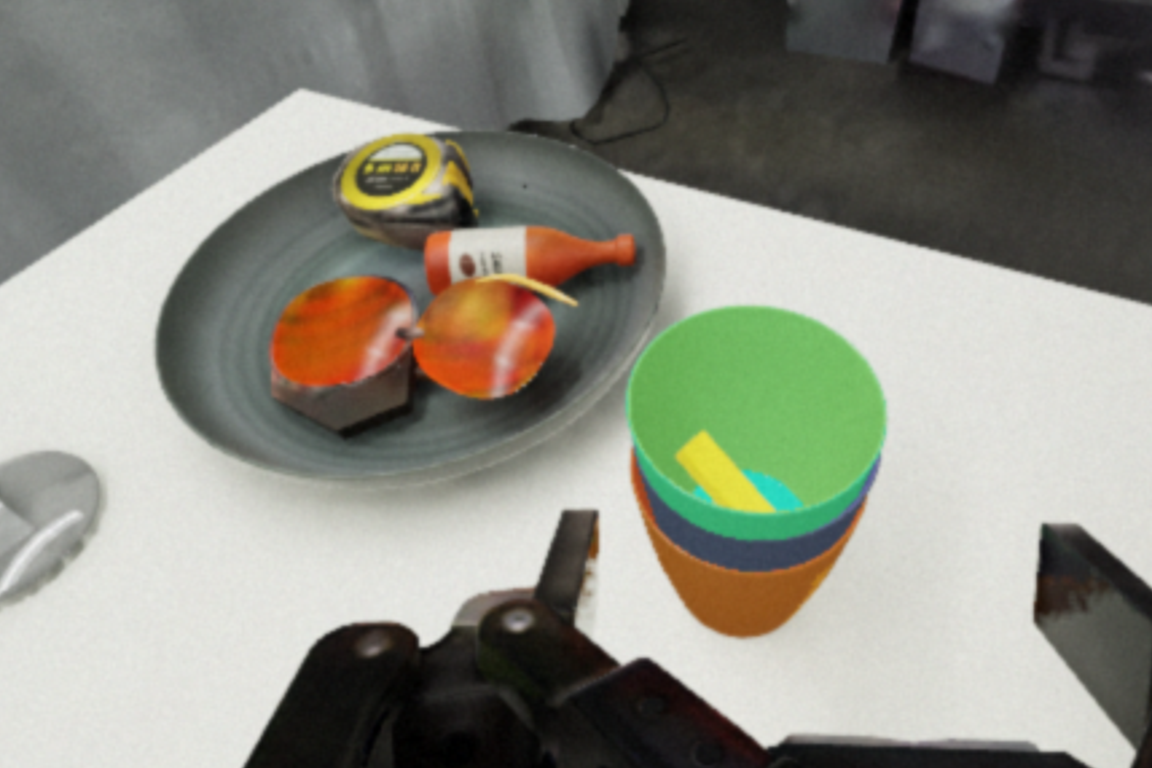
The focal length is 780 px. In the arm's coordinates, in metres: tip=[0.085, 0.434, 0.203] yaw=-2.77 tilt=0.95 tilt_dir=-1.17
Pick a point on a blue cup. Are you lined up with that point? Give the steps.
Blue cup: at (809, 549)
Spot straight below the gripper: (763, 749)
Offset right in the picture ≈ 0.010 m
Offset up in the picture ≈ 0.028 m
Picture right, in the arm's axes = (cos(yaw), sin(yaw)) = (cos(-2.77), sin(-2.77)) = (-0.932, -0.363)
Picture up, in the arm's axes = (-sin(yaw), cos(yaw)) = (0.363, -0.932)
Move = offset right · picture right + offset up · picture up = 0.010 · (-0.932, -0.363) + 0.028 · (0.363, -0.932) = (0.001, -0.030) m
New position = tip + move = (0.085, 0.434) + (0.001, -0.030) = (0.086, 0.404) m
Distance to move = √(0.001² + (-0.030)²) = 0.030 m
Lined up (within 0.02 m)? 0.030 ≥ 0.02, so no
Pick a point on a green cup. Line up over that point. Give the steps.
Green cup: at (766, 363)
Spot straight below the gripper: (763, 749)
Offset right in the picture ≈ 0.002 m
Offset up in the picture ≈ 0.095 m
Picture right, in the arm's axes = (cos(yaw), sin(yaw)) = (cos(-2.77), sin(-2.77)) = (-0.932, -0.363)
Picture up, in the arm's axes = (-sin(yaw), cos(yaw)) = (0.363, -0.932)
Move = offset right · picture right + offset up · picture up = 0.002 · (-0.932, -0.363) + 0.095 · (0.363, -0.932) = (0.033, -0.089) m
New position = tip + move = (0.085, 0.434) + (0.033, -0.089) = (0.118, 0.345) m
Distance to move = √(0.033² + (-0.089)²) = 0.095 m
Lined up already (within 0.02 m)? 0.095 ≥ 0.02, so no
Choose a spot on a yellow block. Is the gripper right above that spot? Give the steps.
Yellow block: at (712, 471)
Spot straight below the gripper: (763, 749)
Offset right in the picture ≈ -0.016 m
Offset up in the picture ≈ 0.069 m
Picture right, in the arm's axes = (cos(yaw), sin(yaw)) = (cos(-2.77), sin(-2.77)) = (-0.932, -0.363)
Picture up, in the arm's axes = (-sin(yaw), cos(yaw)) = (0.363, -0.932)
Move = offset right · picture right + offset up · picture up = -0.016 · (-0.932, -0.363) + 0.069 · (0.363, -0.932) = (0.040, -0.059) m
New position = tip + move = (0.085, 0.434) + (0.040, -0.059) = (0.125, 0.375) m
Distance to move = √(0.040² + (-0.059)²) = 0.071 m
Lined up (within 0.02 m)? 0.071 ≥ 0.02, so no
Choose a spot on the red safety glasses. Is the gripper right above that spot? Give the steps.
Red safety glasses: at (500, 342)
Spot straight below the gripper: (763, 749)
Offset right in the picture ≈ -0.111 m
Offset up in the picture ≈ 0.151 m
Picture right, in the arm's axes = (cos(yaw), sin(yaw)) = (cos(-2.77), sin(-2.77)) = (-0.932, -0.363)
Picture up, in the arm's axes = (-sin(yaw), cos(yaw)) = (0.363, -0.932)
Move = offset right · picture right + offset up · picture up = -0.111 · (-0.932, -0.363) + 0.151 · (0.363, -0.932) = (0.158, -0.100) m
New position = tip + move = (0.085, 0.434) + (0.158, -0.100) = (0.243, 0.334) m
Distance to move = √(0.158² + (-0.100)²) = 0.187 m
Lined up (within 0.02 m)? 0.187 ≥ 0.02, so no
